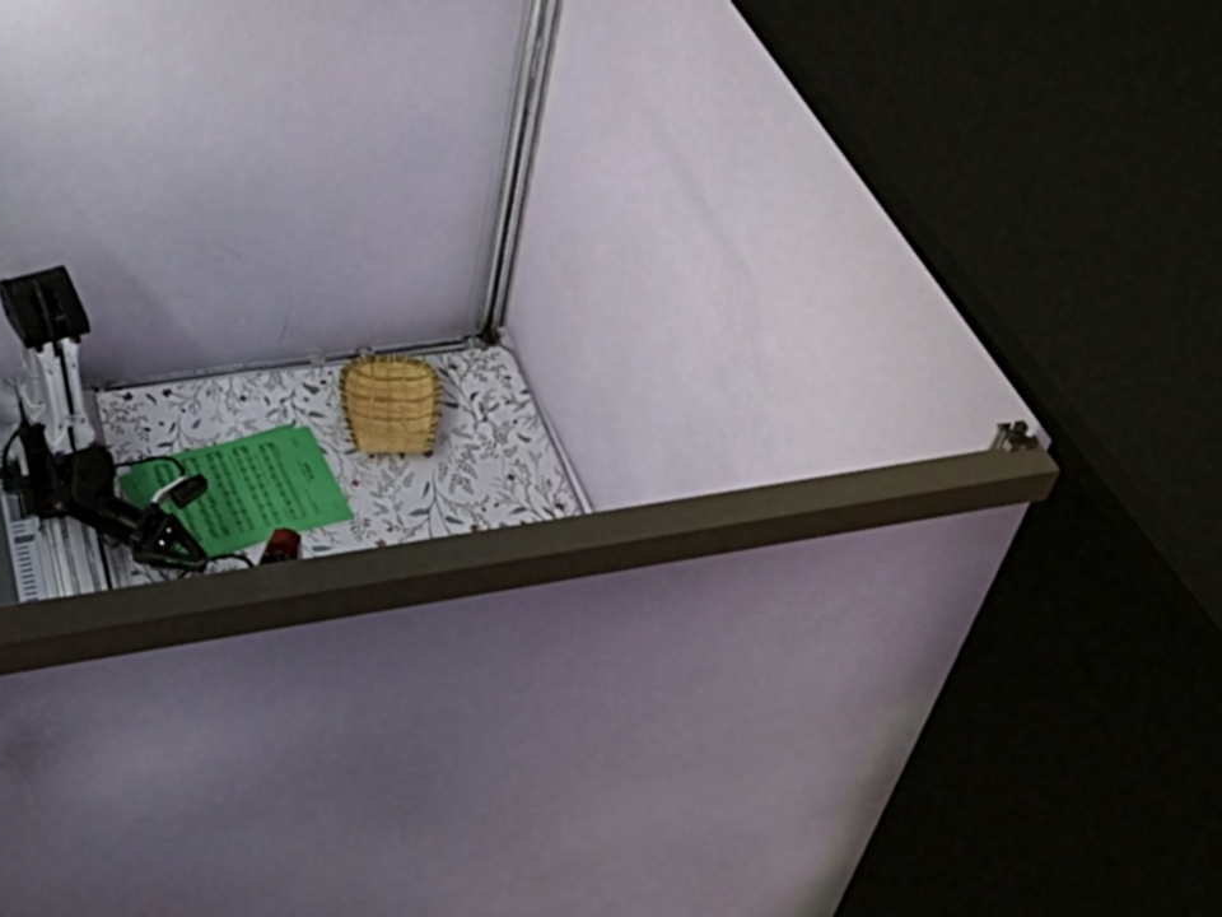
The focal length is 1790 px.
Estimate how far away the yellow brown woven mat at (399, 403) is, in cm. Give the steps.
Physical size ≈ 16.2 cm
Endpoints: (340, 403), (440, 403)
Size in the image = 440 - 340 = 100 px
Distance from the camera = focal length * physical size / size in the image = 1790 * 16.2 / 100 = 290.0 cm
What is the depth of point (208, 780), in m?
1.67
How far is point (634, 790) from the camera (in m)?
1.89
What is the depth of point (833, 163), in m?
1.96
